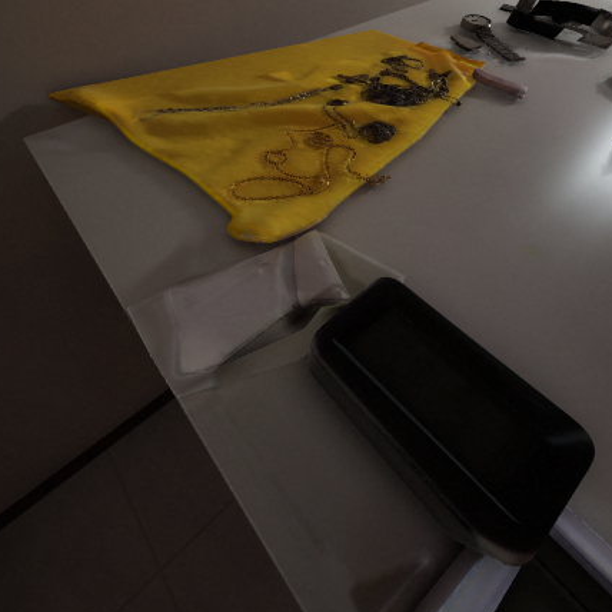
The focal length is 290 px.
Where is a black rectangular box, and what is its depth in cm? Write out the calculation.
Position in the image: (453, 421)
Opposite edges: (398, 476), (494, 356)
Size in pixels = √((494 - 398)² + (476 - 356)²) = 154 px
True size ≈ 6.2 cm
Depth = focal length × true size / size in pixels = 290 × 6.2 / 154 = 11.7 cm
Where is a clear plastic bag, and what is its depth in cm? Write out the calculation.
Position in the image: (253, 303)
Opposite edges: (151, 355), (383, 264)
Size in pixels = √((383 - 151)² + (355 - 264)²) = 249 px
True size ≈ 13.8 cm
Depth = focal length × true size / size in pixels = 290 × 13.8 / 249 = 16.1 cm
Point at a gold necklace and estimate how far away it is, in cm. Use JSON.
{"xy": [316, 139], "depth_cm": 23.5}
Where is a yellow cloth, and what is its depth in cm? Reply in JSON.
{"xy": [222, 150], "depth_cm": 22.8}
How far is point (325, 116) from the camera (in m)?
0.253
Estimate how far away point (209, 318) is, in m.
0.157
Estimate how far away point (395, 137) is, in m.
0.243
